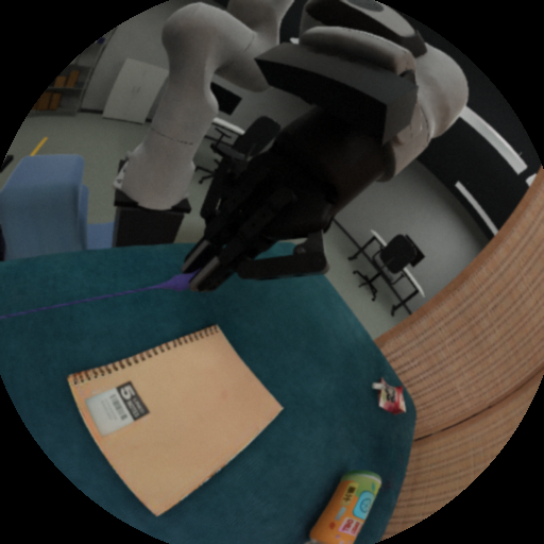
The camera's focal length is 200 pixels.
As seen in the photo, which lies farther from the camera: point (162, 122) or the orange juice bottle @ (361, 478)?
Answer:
point (162, 122)
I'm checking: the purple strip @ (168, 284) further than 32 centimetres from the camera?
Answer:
no
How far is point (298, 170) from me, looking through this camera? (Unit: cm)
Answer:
12.5 centimetres
